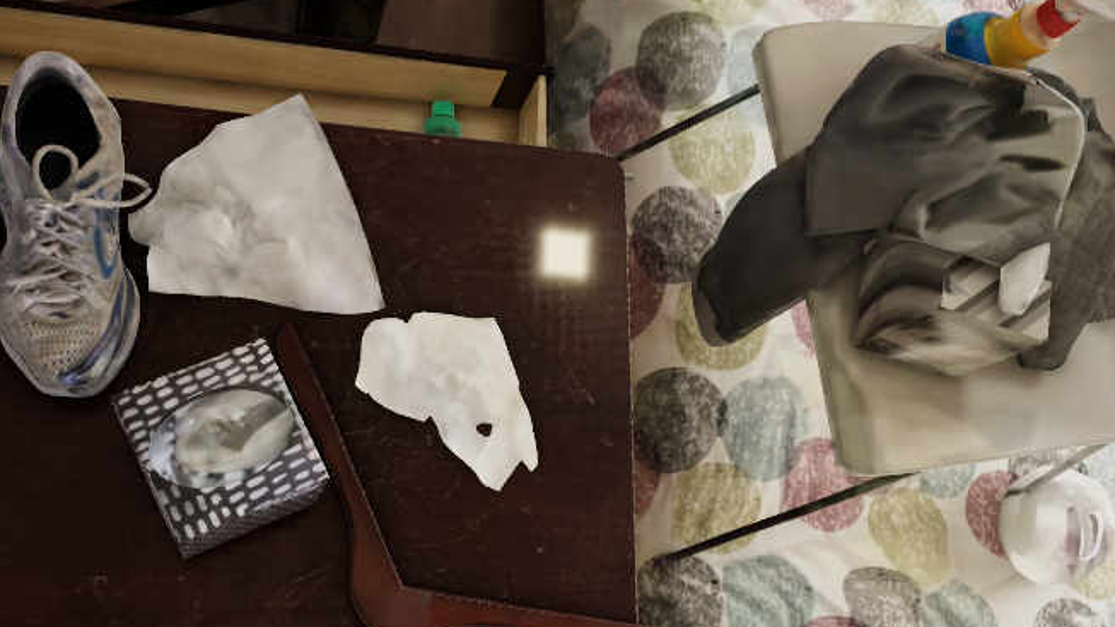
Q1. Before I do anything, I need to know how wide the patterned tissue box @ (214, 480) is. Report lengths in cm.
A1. Roughly 11.4 centimetres.

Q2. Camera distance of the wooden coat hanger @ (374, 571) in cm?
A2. I'd estimate 98.3 centimetres.

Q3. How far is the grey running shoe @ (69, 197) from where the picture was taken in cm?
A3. Approximately 88.7 centimetres.

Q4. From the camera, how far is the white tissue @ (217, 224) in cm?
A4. It's about 98.1 centimetres away.

